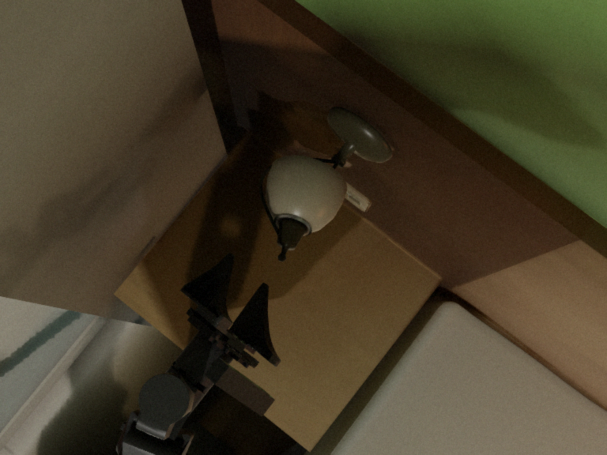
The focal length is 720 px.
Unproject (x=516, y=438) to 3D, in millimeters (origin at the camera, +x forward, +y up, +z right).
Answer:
(1351, -399, 402)

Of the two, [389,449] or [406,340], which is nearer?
[389,449]

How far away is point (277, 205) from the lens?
0.955m

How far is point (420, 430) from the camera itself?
1350 mm

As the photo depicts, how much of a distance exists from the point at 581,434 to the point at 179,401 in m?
0.886

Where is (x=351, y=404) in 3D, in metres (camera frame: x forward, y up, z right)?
(1.481, -0.366, 0.099)

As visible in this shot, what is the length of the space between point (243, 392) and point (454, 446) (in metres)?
0.665

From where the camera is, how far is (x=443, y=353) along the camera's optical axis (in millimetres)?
1377

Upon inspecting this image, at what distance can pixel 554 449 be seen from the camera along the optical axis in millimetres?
1349

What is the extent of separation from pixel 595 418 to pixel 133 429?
0.916m

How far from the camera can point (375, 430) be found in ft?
4.420

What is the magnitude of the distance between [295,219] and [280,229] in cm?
2.4

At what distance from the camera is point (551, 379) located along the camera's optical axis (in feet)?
4.507

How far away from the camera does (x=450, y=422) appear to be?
1.353 m

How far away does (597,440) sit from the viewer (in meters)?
1.354

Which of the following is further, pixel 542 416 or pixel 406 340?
pixel 406 340

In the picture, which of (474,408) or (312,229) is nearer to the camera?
(312,229)
